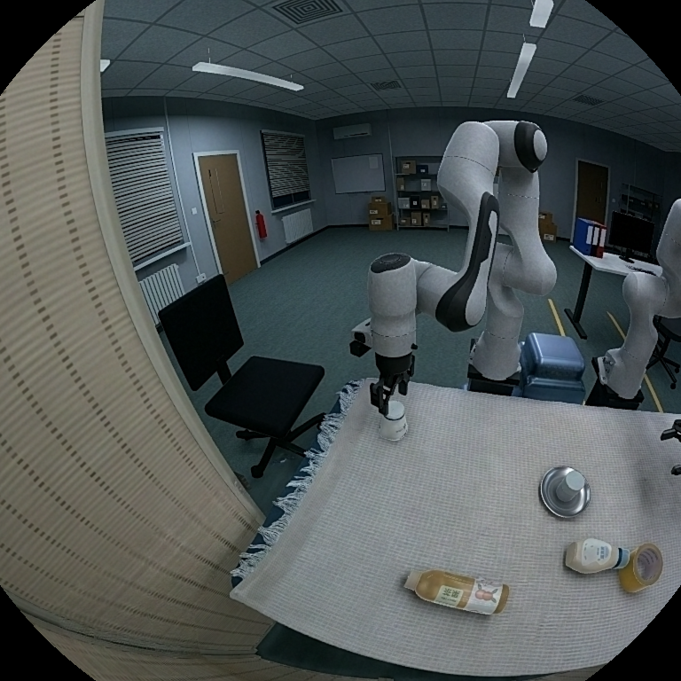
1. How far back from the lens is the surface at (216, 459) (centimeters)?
45.3 cm
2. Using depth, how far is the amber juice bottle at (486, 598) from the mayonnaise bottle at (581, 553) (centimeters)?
21.4 cm
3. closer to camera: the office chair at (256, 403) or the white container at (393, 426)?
The white container
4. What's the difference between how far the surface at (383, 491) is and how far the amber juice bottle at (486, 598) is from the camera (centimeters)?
27.4 cm
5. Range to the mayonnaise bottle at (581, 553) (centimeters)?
29.4 cm
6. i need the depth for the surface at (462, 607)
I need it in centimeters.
29.4 cm
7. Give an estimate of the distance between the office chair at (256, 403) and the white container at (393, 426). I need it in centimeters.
80.4 cm
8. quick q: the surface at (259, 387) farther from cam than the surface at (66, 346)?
Yes
